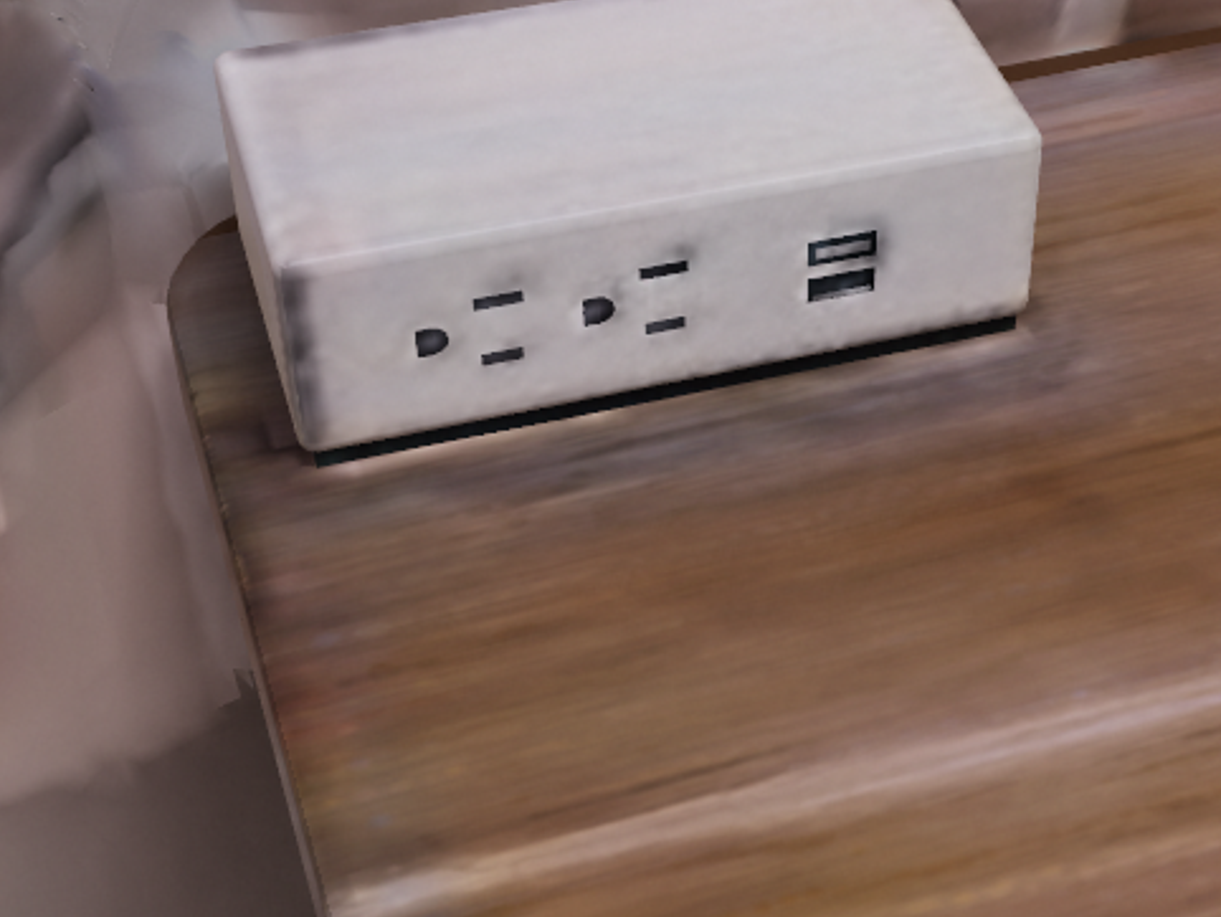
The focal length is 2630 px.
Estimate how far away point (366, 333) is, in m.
0.455
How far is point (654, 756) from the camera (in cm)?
43.0
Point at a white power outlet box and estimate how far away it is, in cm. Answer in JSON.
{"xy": [809, 160], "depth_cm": 47.1}
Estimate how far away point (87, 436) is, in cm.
53.1
